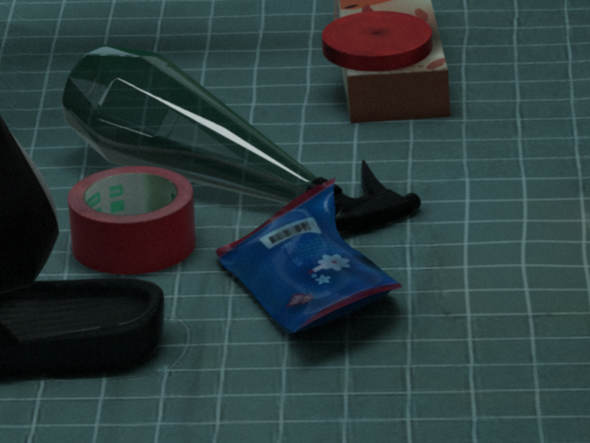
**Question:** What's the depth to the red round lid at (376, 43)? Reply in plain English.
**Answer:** That's 272 cm.

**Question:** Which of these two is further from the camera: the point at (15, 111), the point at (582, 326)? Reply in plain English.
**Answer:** The point at (15, 111), by depth.

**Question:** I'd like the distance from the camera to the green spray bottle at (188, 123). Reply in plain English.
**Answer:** The camera is 258 cm from the green spray bottle at (188, 123).

